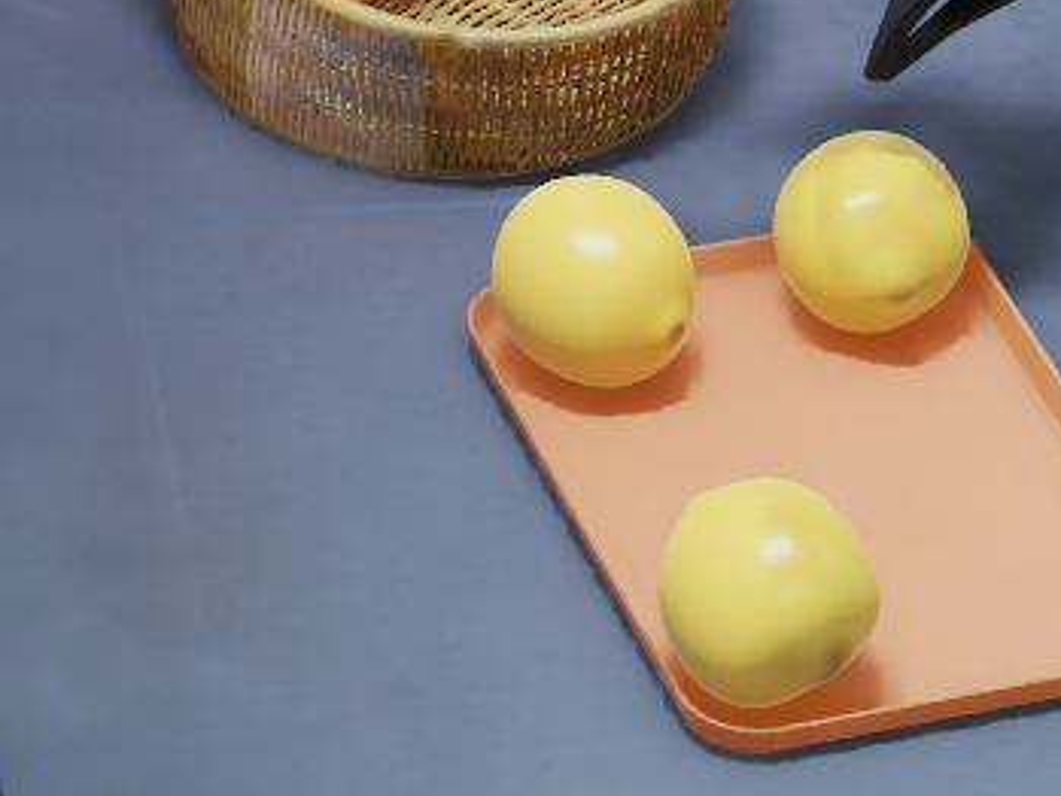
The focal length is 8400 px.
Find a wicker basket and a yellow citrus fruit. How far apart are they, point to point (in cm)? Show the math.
Wicker basket: at (226, 16), depth ≈ 338.9 cm
Yellow citrus fruit: at (576, 268), depth ≈ 323.8 cm
Gap across the image ≈ 18.5 cm
Depth gap = 338.9 - 323.8 = 15.1 cm
Straight-line distance = √(gap across the image² + depth gap²) = √(18.5² + 15.1²) = 23.9 cm
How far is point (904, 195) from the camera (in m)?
3.29
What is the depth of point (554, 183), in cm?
326.4
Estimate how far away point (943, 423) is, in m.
3.29
